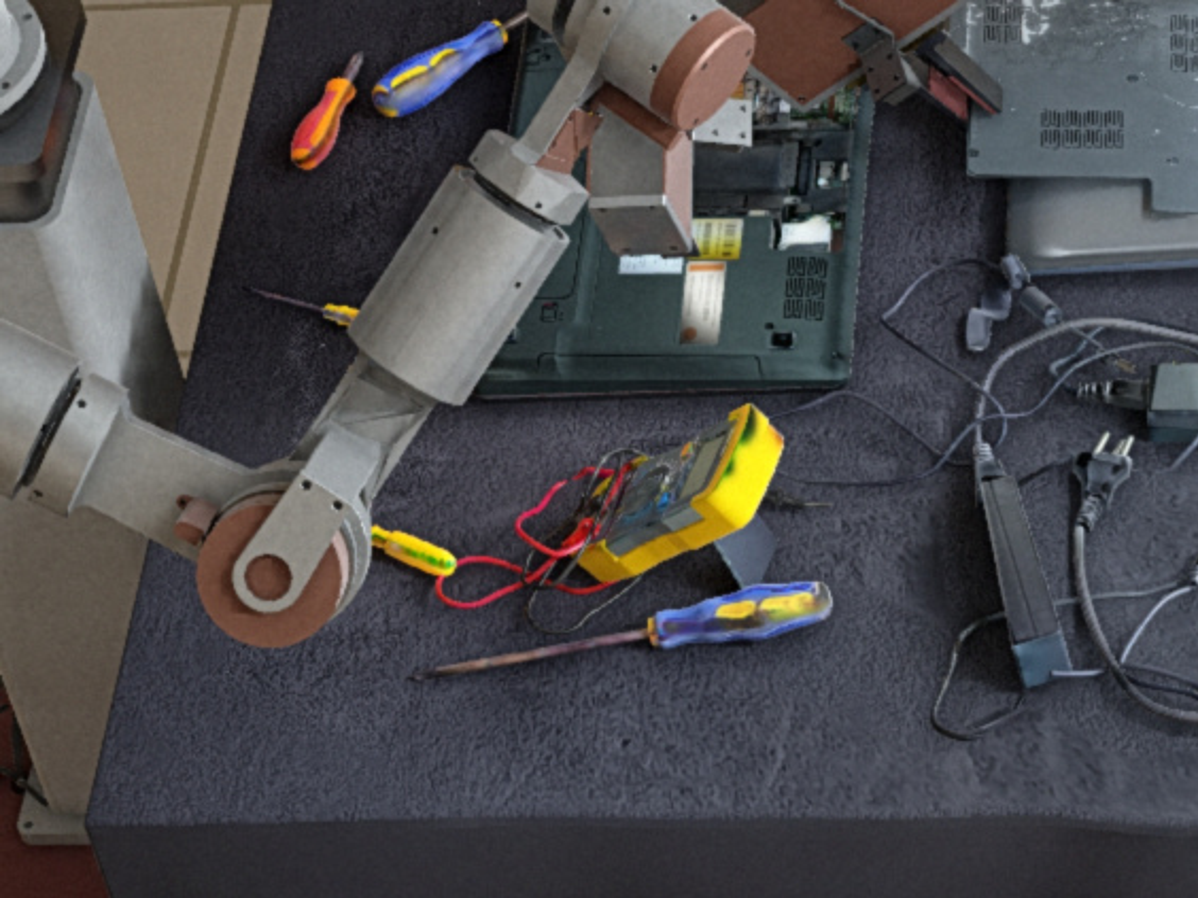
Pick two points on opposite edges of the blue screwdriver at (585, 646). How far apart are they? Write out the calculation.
Actual span ≈ 24.7 cm
Edge pixels: (413, 681), (830, 598)
Span in the image = √((830 − 413)² + (681 − 598)²) = 425 px
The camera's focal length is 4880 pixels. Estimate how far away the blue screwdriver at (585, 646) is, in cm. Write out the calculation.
Distance = focal length × actual span / span in the image = 4880 × 24.7 / 425 = 283.6 cm
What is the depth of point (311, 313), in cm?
305.0
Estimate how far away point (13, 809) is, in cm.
338.9
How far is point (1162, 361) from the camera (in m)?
2.93
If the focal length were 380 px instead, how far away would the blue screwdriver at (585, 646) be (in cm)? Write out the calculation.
Distance = focal length × actual span / span in the image = 380 × 24.7 / 425 = 22.1 cm
